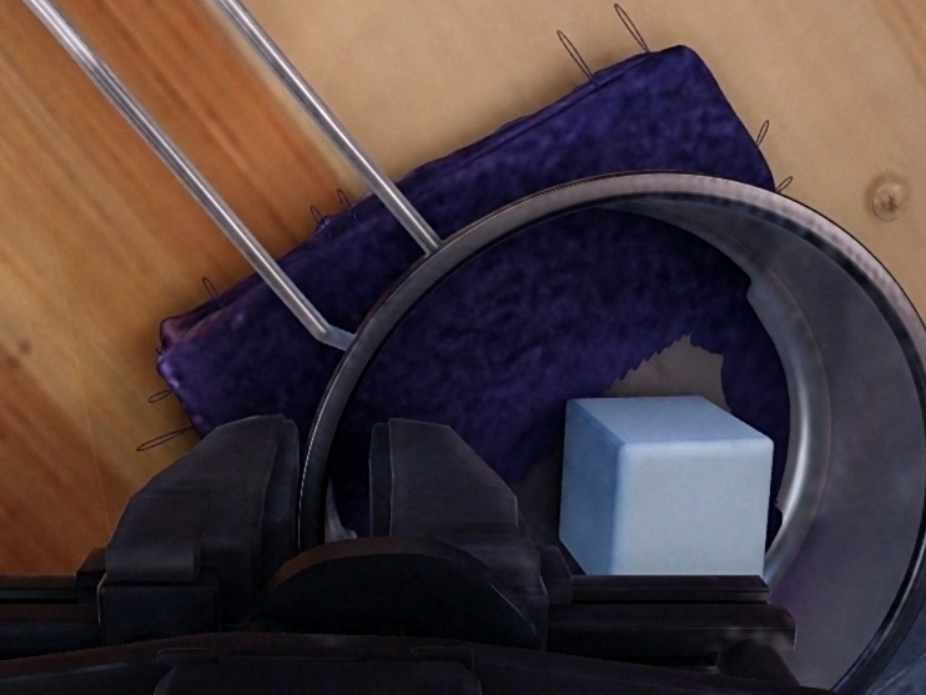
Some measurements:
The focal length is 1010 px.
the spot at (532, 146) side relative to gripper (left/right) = right
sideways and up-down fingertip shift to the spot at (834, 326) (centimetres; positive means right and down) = +7.6, -2.3
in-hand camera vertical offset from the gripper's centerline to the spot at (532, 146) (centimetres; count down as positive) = -5.0
